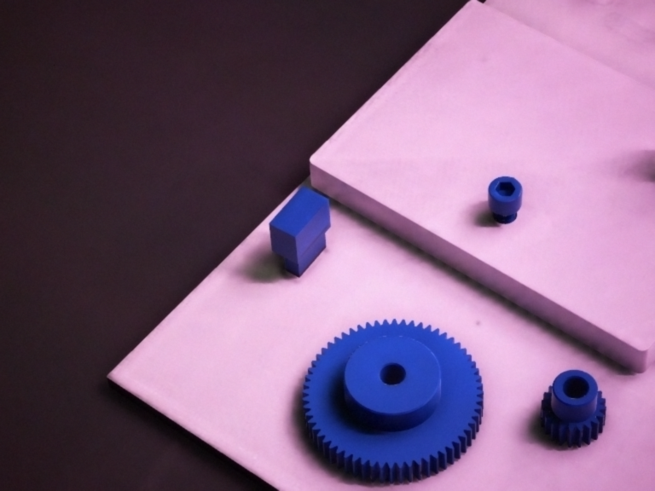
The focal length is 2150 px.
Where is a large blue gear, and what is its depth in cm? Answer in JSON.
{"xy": [402, 430], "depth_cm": 73.1}
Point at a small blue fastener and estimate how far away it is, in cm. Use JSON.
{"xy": [499, 199], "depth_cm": 77.0}
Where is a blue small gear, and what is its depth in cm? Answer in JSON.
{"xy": [565, 403], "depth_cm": 72.3}
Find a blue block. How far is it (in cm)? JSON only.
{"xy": [313, 219], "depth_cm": 77.2}
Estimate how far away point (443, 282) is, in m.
0.783
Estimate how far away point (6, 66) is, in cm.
87.0
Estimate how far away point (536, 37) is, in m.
0.839
